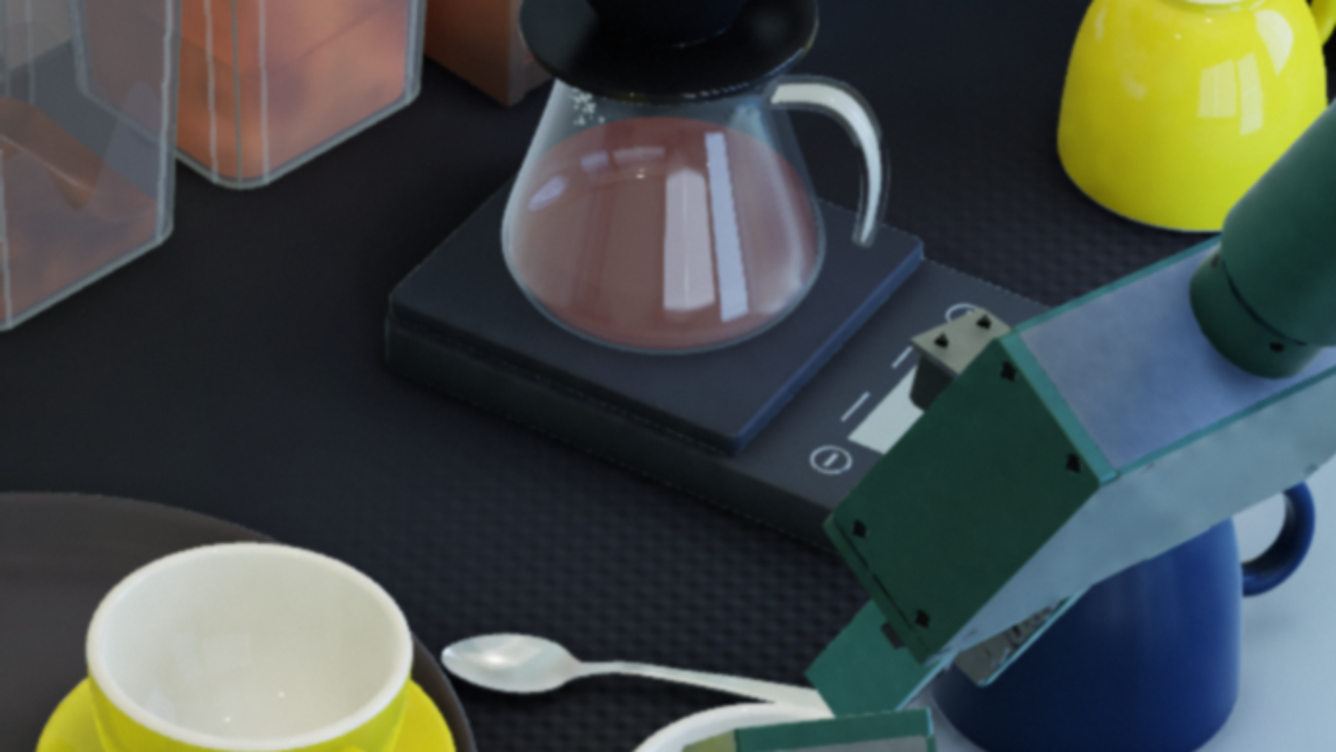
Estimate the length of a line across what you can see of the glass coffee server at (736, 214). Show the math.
Actual span: about 12.3 cm
Opposite edges: (504, 219), (884, 212)
Apparent span = sqrt((884 - 504)^2 + (219 - 212)^2) = 380 px
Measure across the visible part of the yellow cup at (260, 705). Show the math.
Actual span: about 9.1 cm
Opposite edges: (91, 701), (405, 710)
Apparent span = sqrt((405 - 91)^2 + (710 - 701)^2) = 314 px
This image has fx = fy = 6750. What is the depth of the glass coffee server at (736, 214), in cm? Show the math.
Depth = focal length * actual span / apparent span = 6750 * 12.3 / 380 = 218.5 cm
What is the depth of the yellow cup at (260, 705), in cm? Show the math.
Depth = focal length * actual span / apparent span = 6750 * 9.1 / 314 = 195.6 cm
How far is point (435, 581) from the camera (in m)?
2.113
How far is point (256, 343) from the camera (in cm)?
219.5
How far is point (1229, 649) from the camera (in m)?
2.064
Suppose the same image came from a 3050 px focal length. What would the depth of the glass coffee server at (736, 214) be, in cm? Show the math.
Depth = focal length * actual span / apparent span = 3050 * 12.3 / 380 = 98.7 cm
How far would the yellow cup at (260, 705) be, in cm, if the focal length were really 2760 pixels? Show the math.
Depth = focal length * actual span / apparent span = 2760 * 9.1 / 314 = 80.0 cm
